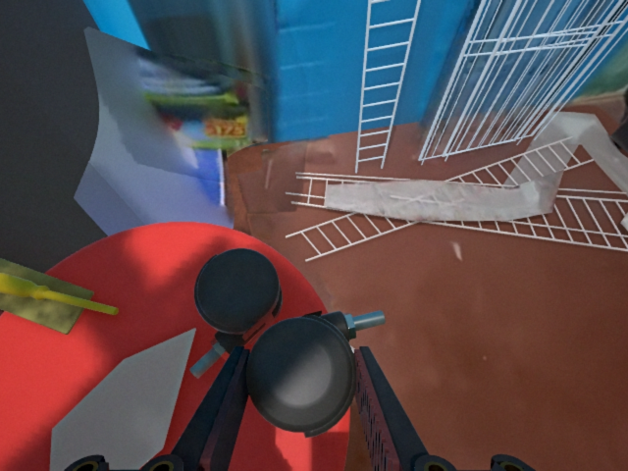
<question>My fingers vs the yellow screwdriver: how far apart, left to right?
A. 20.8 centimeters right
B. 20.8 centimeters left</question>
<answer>B</answer>
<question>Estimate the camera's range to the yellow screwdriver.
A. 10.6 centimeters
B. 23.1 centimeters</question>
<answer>B</answer>
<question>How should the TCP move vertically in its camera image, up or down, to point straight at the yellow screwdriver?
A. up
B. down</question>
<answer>A</answer>
